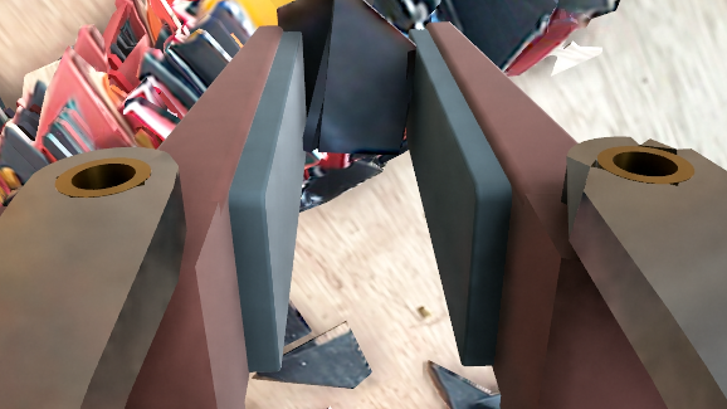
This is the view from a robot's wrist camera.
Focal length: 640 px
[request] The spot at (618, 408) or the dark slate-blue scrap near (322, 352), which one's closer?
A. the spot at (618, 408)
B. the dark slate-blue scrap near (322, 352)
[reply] A
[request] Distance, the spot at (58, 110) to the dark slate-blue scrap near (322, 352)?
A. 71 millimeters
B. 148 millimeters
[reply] B
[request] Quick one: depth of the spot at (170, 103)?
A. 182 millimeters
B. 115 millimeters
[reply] A
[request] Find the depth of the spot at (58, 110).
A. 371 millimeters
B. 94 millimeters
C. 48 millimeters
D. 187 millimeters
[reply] D
